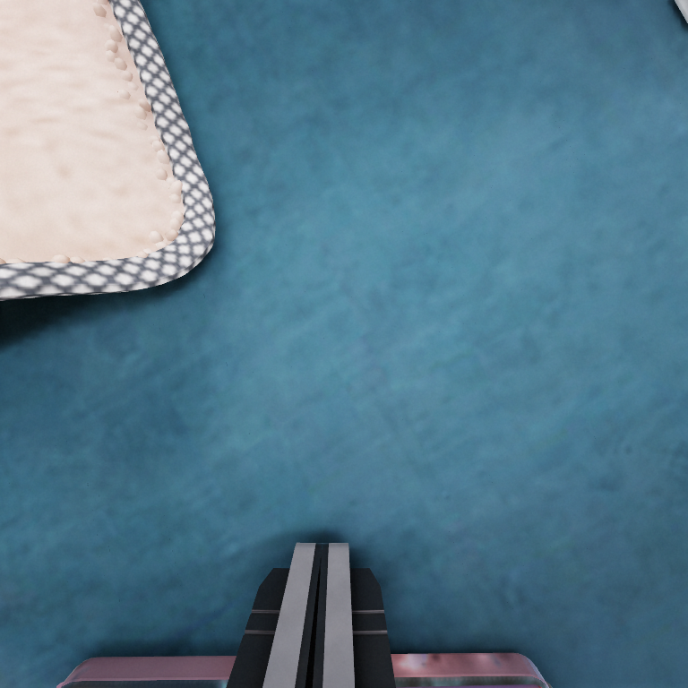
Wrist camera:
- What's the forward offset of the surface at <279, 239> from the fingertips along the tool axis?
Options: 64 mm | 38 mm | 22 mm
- 22 mm
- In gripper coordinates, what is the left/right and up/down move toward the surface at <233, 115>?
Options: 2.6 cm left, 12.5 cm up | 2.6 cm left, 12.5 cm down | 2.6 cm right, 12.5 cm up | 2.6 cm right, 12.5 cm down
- 2.6 cm left, 12.5 cm up
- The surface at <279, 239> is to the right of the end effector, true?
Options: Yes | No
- No
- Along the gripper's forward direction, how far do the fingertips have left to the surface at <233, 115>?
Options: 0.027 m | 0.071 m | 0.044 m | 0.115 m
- 0.027 m
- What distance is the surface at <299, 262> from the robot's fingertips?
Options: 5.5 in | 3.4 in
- 3.4 in
